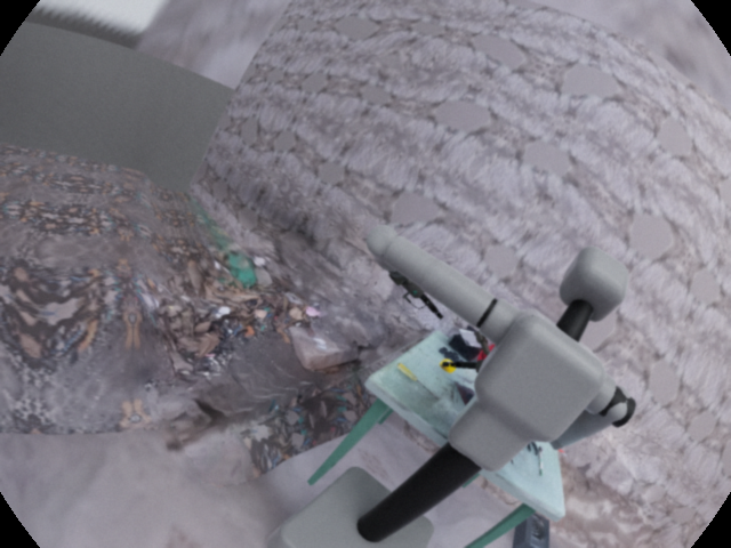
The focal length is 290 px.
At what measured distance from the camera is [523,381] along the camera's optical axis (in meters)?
0.515

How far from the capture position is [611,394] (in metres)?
0.459

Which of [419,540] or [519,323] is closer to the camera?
[519,323]

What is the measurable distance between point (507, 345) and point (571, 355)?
14.2 centimetres

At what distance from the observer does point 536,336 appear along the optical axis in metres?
0.508

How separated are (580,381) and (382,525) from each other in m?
0.759

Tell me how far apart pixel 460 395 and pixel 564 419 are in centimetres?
60.7

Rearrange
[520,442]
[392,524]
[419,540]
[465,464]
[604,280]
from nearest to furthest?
1. [604,280]
2. [520,442]
3. [465,464]
4. [392,524]
5. [419,540]

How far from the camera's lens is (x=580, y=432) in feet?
1.824

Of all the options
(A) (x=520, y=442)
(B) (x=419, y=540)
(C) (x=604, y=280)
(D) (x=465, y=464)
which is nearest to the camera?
(C) (x=604, y=280)

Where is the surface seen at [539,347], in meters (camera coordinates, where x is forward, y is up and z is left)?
(0.502, -0.147, -0.348)

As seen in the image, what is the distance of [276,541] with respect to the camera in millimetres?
651

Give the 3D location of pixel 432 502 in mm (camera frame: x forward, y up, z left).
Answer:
(642, -652, -190)

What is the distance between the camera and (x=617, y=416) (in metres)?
0.439

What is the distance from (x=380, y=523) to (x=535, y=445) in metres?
0.668

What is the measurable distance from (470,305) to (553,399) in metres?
0.286

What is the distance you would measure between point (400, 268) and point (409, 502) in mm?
686

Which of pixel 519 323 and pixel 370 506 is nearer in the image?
pixel 519 323

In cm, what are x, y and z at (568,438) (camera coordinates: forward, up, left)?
(61.3, -47.9, -58.9)

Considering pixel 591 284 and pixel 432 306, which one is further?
pixel 432 306

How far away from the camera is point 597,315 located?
1.727 feet

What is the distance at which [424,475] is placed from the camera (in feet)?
2.198

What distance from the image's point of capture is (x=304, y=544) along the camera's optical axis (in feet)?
2.109
